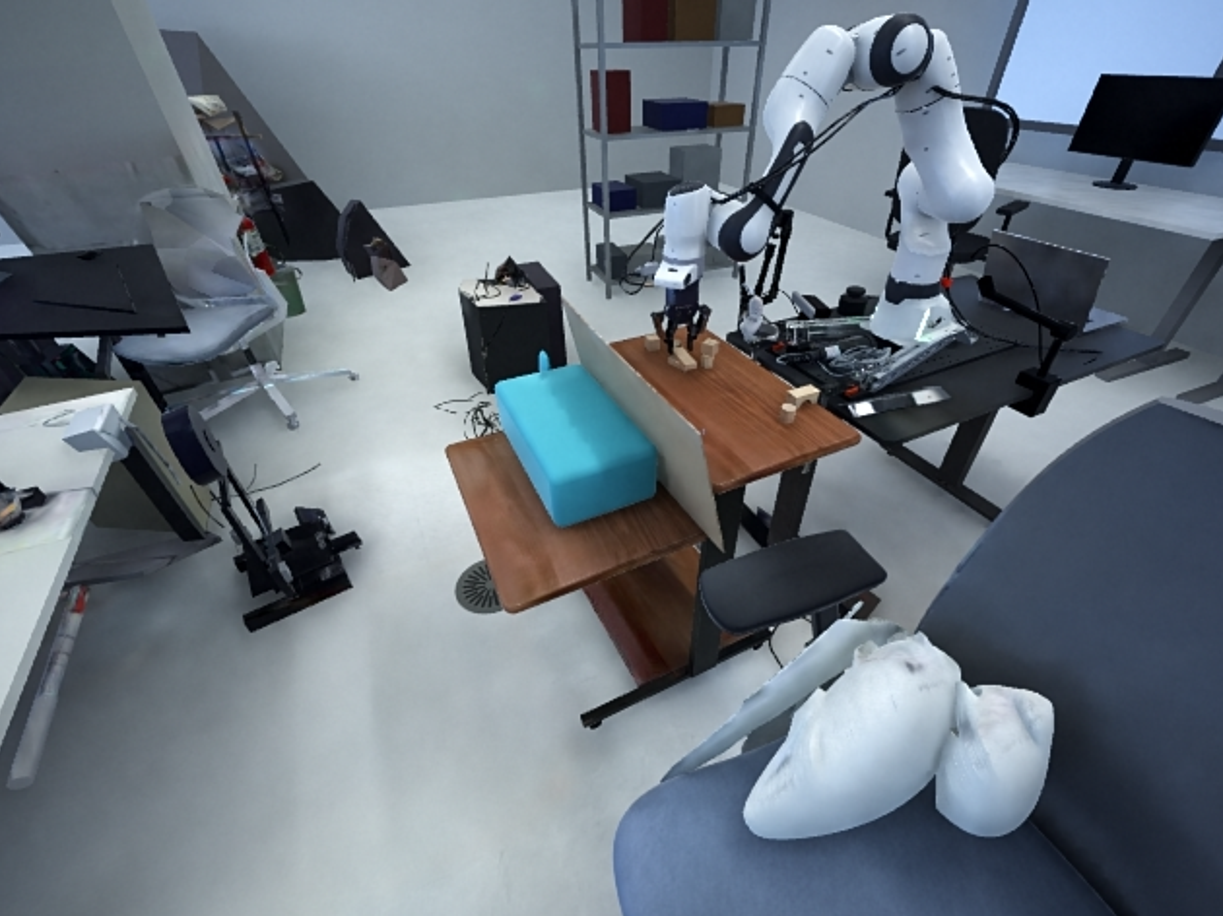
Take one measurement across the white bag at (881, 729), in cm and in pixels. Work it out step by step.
Real span ≈ 27.0 cm
Edge pixels: (826, 834), (928, 640)
Span in the image = √((928 − 826)² + (834 − 640)²) = 219 px
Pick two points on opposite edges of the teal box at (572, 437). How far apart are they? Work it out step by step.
Real span ≈ 24.5 cm
Edge pixels: (522, 465), (623, 410)
Span in the image = √((623 − 522)² + (465 − 410)²) = 115 px
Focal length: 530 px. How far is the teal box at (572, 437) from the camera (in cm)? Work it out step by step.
Depth = focal length × real span / span in the image = 530 × 24.5 / 115 = 112.9 cm
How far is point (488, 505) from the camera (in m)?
1.089
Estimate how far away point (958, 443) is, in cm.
189.4
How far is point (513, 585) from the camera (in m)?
0.926
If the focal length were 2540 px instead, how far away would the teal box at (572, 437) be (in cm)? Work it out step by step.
Depth = focal length × real span / span in the image = 2540 × 24.5 / 115 = 541.1 cm
